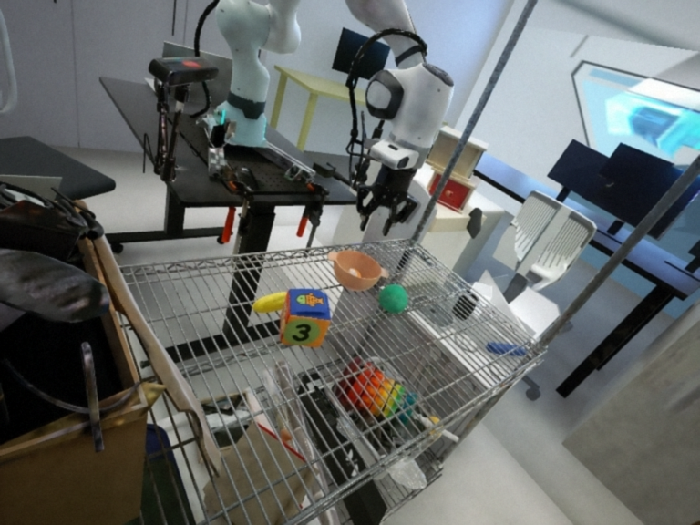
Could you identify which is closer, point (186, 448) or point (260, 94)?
point (186, 448)

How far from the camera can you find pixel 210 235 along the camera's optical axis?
2.01 m

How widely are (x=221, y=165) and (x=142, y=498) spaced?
786 mm

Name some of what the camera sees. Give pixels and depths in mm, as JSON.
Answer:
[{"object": "colourful toy cube", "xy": [298, 328], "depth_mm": 658}]

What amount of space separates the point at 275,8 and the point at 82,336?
957 millimetres

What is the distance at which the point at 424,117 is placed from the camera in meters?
0.68

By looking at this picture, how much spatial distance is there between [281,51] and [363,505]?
1.30 metres

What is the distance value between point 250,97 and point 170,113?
1.329ft

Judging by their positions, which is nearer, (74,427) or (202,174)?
(74,427)

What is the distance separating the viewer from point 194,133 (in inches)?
49.37

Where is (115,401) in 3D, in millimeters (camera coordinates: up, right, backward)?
(-112, -189, -297)

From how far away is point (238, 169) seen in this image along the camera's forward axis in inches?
44.62

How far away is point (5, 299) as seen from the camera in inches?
11.21

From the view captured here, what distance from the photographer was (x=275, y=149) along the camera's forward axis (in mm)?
1278

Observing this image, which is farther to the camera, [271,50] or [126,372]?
[271,50]

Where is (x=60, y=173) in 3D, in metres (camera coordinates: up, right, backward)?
(0.320, -1.042, -1.324)

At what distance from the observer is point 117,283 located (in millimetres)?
398

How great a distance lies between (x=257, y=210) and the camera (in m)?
1.16
